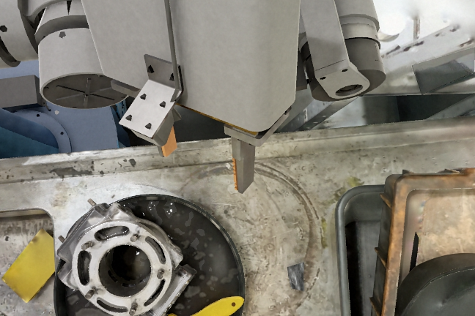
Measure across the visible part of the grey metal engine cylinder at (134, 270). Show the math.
Real span ~ 17.2 cm
Edge pixels: (71, 226), (175, 299)
Span in the image = sqrt((175 - 71)**2 + (299 - 226)**2) = 127 px
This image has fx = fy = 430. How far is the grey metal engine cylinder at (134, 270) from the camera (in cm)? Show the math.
Distance from the camera = focal length * real span / span in the image = 430 * 17.2 / 127 = 58.2 cm
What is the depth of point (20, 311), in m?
0.94
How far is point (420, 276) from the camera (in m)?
0.56
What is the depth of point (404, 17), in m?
0.65
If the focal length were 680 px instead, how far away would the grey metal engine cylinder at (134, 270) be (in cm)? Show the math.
Distance from the camera = focal length * real span / span in the image = 680 * 17.2 / 127 = 92.1 cm
